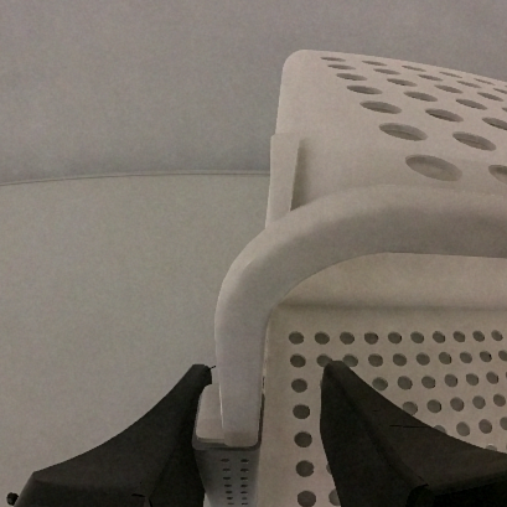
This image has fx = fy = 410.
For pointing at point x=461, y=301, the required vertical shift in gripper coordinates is down.
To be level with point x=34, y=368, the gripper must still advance 3.6 in.
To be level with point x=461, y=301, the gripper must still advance 5.2 in.
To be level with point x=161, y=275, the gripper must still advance 6.2 in.
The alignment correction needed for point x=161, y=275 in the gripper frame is 2.5 in to the left and 0.6 in down.
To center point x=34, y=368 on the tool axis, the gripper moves 5.4 in to the left and 2.0 in down.
